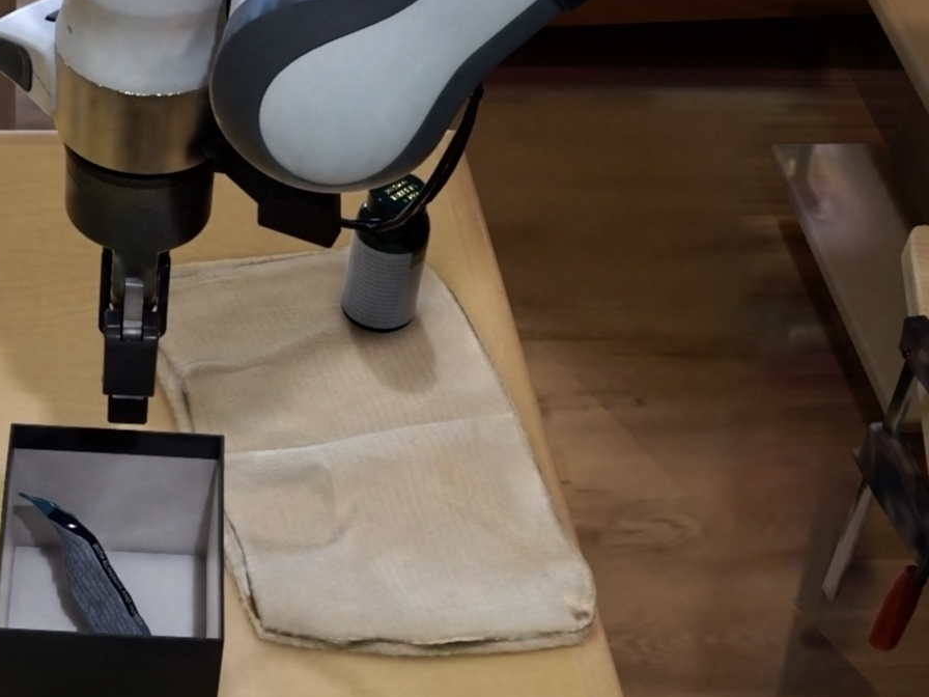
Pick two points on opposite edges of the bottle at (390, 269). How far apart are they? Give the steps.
Real span ≈ 5.0 cm
Endpoints: (347, 262), (421, 275)
Span in pixels = √((421 − 347)² + (275 − 262)²) = 75 px
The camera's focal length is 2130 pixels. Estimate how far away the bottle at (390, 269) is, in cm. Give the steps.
Distance = focal length × real span / span in pixels = 2130 × 5.0 / 75 = 142.0 cm
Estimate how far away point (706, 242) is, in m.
2.780
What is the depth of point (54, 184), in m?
1.518
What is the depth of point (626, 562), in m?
2.377
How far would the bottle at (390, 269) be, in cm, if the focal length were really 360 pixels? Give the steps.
Distance = focal length × real span / span in pixels = 360 × 5.0 / 75 = 24.0 cm
